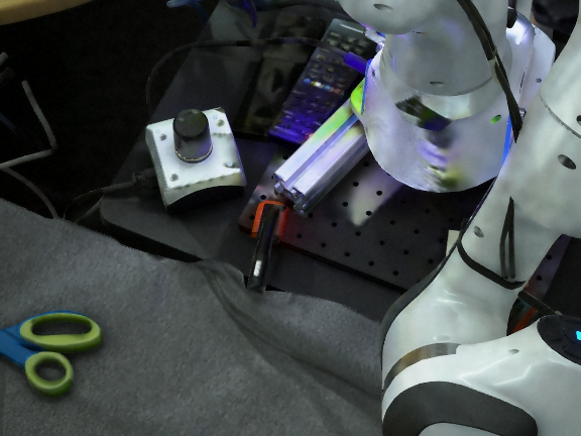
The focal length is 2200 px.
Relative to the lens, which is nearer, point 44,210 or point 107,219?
point 107,219

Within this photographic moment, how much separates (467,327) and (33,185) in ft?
4.53

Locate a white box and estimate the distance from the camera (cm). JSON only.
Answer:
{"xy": [186, 151], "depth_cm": 213.2}

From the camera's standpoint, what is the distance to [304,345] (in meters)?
2.08

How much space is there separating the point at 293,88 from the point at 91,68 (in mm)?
988

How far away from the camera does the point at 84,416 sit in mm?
2062

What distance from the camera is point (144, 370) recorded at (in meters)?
2.08

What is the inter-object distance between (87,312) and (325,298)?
0.23 m

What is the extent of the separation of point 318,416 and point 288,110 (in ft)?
1.07

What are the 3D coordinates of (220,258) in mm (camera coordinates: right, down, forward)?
(-68, 40, 2146)

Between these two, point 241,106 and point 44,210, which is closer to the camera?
point 241,106

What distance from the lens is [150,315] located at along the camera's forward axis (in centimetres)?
211.5

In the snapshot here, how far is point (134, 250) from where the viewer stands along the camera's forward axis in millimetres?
2155

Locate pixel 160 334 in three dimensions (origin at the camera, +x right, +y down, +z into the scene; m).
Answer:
(-0.124, 0.111, 2.105)

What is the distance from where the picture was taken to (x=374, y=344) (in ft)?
6.79

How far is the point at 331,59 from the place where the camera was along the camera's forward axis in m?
2.23

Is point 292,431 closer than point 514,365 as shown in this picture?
No

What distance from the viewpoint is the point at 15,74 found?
3.15m
